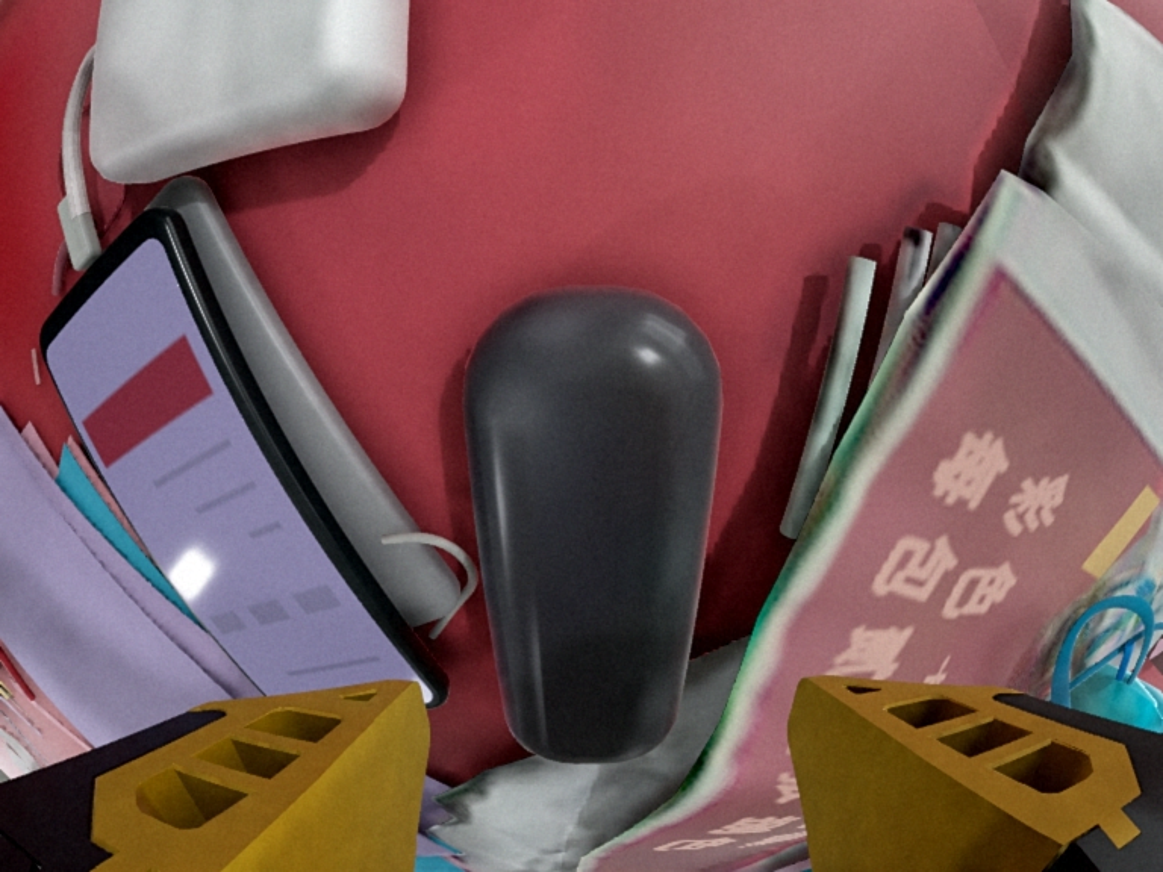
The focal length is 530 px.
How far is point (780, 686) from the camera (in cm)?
11.8
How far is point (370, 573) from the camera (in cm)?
12.8
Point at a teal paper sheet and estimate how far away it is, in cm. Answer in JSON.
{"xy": [76, 485], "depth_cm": 12.5}
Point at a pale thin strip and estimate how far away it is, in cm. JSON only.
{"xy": [854, 320], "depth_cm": 9.7}
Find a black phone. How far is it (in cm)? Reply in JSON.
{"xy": [214, 457], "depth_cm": 10.8}
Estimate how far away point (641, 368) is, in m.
0.08
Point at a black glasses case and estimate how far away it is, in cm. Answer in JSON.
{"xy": [571, 485], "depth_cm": 9.2}
